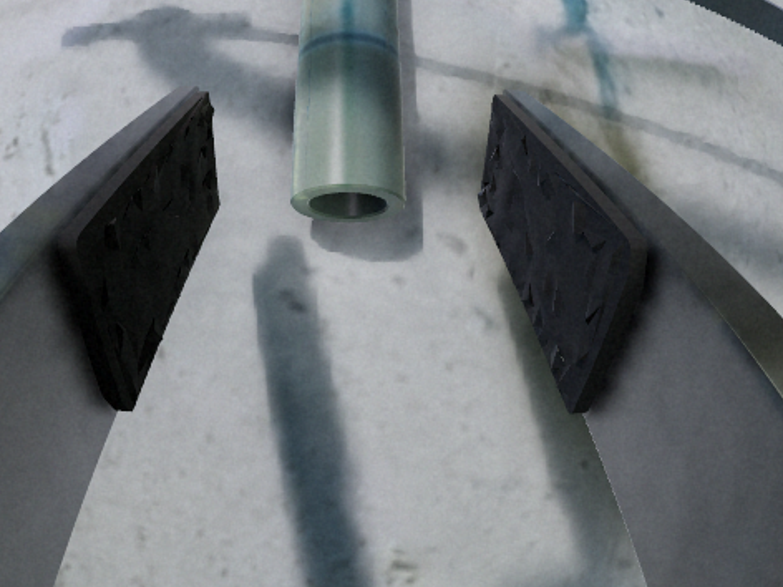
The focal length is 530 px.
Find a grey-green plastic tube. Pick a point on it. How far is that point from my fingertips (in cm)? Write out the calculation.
Where the fingertips would meet: pixel (350, 149), depth ≈ 9.1 cm
Grey-green plastic tube: pixel (337, 33), depth ≈ 10.8 cm
Ahead = object depth - fingertip depth = 10.8 - 9.1 = 1.7 cm
Right of the fingertips ≈ -0.3 cm
Down from the fingertips ≈ -2.9 cm
Straight-line distance = √(ahead² + right² + down²) = √(1.7² + (-0.3)² + (-2.9)²) = 3.4 cm
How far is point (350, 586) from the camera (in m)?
0.10
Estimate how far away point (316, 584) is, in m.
0.10
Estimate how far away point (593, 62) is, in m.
0.14
